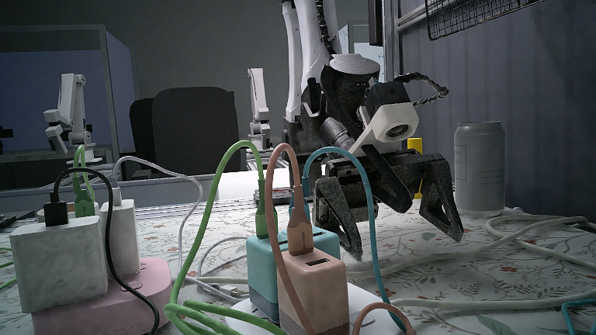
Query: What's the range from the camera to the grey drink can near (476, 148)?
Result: 543 mm
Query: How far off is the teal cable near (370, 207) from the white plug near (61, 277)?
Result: 221 mm
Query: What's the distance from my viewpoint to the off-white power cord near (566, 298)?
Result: 302 mm
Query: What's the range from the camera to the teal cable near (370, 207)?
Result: 245 mm
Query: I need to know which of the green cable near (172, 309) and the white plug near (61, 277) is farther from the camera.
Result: The white plug
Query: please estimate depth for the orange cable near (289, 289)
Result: 164 mm
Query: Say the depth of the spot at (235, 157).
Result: 2259 mm
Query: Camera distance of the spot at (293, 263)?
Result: 214 mm
